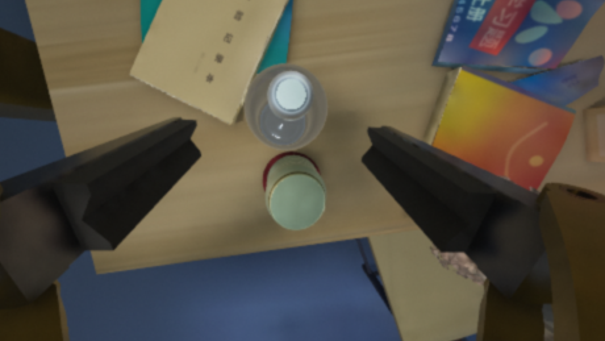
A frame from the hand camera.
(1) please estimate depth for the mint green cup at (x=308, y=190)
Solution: Around 221 mm.
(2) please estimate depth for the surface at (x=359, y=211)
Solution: Around 355 mm.
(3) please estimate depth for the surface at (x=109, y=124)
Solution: Around 291 mm.
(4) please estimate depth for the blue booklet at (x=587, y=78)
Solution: Around 340 mm.
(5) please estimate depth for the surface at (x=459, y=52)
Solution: Around 314 mm.
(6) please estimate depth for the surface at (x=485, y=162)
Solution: Around 339 mm.
